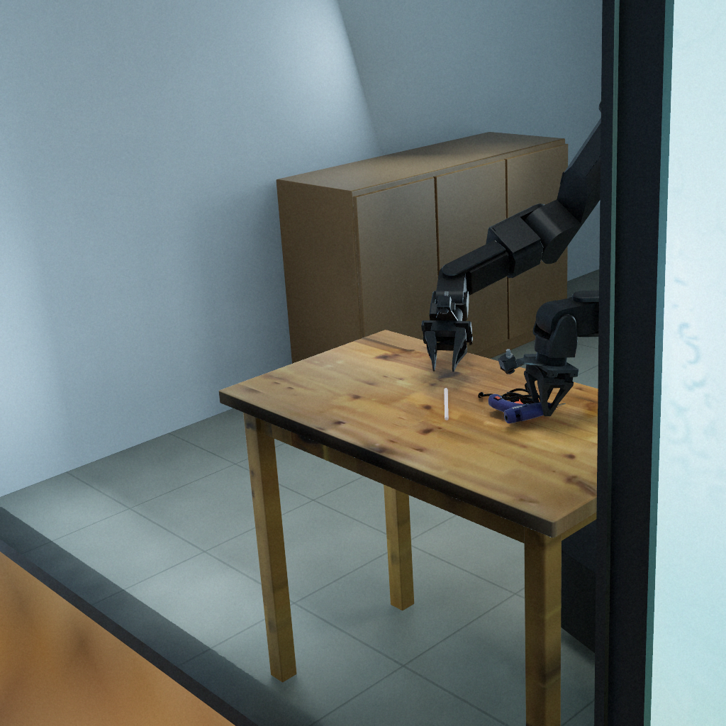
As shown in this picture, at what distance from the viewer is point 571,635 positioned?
2.574 m

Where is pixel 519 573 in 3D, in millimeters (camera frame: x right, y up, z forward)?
(417, -561, 2921)

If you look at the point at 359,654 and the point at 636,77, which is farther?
the point at 359,654

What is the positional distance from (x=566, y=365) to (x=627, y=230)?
63.2 cm

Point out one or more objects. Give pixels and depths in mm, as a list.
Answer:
- blue glue gun (526, 411): 2036 mm

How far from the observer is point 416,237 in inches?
156.62

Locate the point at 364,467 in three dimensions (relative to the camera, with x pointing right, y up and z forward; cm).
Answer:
(0.3, -20.0, 209.4)

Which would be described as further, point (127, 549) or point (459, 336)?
point (127, 549)

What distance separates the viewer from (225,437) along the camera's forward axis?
3874mm

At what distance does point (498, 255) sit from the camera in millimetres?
2353

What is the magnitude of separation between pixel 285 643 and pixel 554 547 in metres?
0.932

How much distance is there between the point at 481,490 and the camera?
1.823 meters

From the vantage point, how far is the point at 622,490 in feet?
5.068

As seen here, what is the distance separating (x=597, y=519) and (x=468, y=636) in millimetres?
1173

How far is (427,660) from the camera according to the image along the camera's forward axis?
8.481 feet

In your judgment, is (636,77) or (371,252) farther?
(371,252)

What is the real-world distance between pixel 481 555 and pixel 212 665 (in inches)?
32.26

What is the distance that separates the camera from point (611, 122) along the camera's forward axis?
4.516 feet
